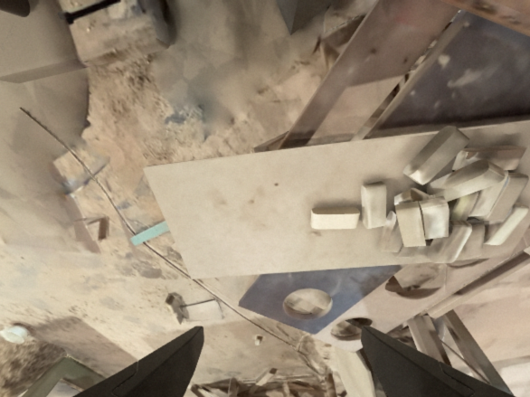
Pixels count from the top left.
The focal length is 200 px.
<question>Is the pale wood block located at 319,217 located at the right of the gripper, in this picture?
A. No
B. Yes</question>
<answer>B</answer>
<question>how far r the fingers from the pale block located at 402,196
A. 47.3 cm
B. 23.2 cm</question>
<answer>B</answer>
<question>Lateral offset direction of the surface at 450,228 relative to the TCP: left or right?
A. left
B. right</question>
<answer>B</answer>
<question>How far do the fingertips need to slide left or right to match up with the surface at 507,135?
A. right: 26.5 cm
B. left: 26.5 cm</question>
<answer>A</answer>
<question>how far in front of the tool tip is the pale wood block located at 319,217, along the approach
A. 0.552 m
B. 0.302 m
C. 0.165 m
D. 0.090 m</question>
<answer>C</answer>
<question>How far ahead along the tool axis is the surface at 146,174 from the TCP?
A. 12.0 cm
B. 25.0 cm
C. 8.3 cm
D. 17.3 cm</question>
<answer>D</answer>
